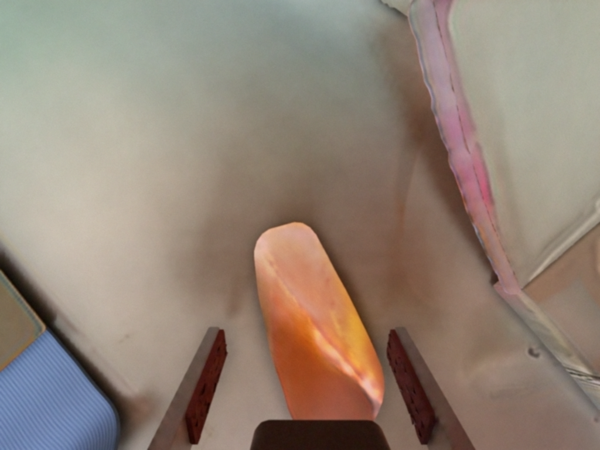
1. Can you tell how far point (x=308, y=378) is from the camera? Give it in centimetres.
Approximately 13.3 centimetres.
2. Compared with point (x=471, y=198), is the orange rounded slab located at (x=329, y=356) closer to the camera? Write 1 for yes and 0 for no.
0
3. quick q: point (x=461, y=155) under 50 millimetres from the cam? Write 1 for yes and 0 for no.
0
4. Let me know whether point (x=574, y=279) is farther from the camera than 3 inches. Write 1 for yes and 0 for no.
1
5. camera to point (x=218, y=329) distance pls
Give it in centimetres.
That's 12.1 centimetres.
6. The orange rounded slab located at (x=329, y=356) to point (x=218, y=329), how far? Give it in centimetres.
The distance is about 6.0 centimetres.
